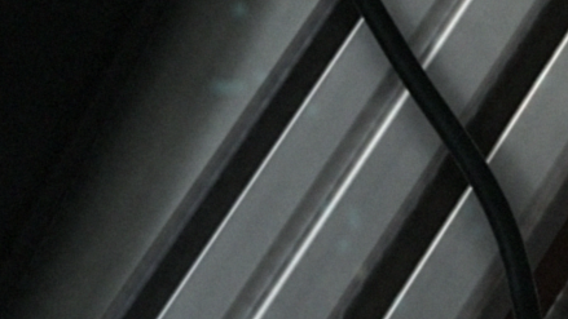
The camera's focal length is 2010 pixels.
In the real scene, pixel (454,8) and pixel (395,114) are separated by 1 inch, point to point.
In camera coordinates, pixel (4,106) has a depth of 16 inches.
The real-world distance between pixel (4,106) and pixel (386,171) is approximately 3 inches.
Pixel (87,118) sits 17 inches from the camera.
